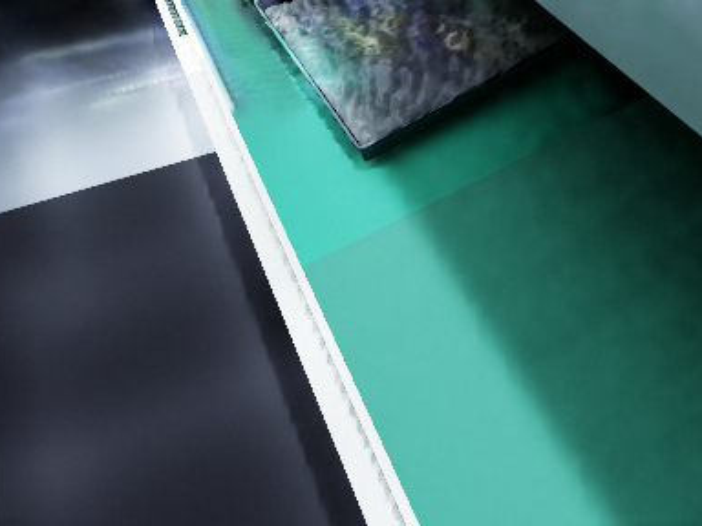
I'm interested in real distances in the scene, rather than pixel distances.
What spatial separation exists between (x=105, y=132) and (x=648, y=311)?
578 mm

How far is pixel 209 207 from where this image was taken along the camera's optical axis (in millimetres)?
532

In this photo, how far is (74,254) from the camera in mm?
499

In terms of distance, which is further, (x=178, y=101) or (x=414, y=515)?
(x=178, y=101)

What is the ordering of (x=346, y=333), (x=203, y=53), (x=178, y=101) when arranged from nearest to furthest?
1. (x=346, y=333)
2. (x=203, y=53)
3. (x=178, y=101)

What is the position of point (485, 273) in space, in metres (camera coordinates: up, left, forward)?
(-0.006, -0.084, 0.320)

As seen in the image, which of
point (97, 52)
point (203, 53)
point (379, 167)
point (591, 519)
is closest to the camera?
point (591, 519)

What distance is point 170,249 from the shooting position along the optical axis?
0.50 metres

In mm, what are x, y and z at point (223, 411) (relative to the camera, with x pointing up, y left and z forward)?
(-118, 100, 408)

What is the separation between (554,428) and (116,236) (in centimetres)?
43.2

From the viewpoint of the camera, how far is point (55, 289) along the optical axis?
47.7cm

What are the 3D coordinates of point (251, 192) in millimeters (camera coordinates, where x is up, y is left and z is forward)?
(55, 78, 407)

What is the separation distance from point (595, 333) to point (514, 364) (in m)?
0.05

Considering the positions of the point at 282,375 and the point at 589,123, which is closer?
the point at 589,123

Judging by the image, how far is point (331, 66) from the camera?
431mm

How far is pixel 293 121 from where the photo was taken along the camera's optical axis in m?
0.42

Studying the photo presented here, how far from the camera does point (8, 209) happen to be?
0.53m

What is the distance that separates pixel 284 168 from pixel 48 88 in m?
0.44

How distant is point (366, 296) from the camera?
0.33 meters

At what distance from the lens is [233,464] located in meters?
0.39

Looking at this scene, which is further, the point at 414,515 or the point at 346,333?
the point at 346,333

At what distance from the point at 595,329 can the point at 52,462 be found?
0.39m

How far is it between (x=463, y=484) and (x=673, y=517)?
0.10 meters
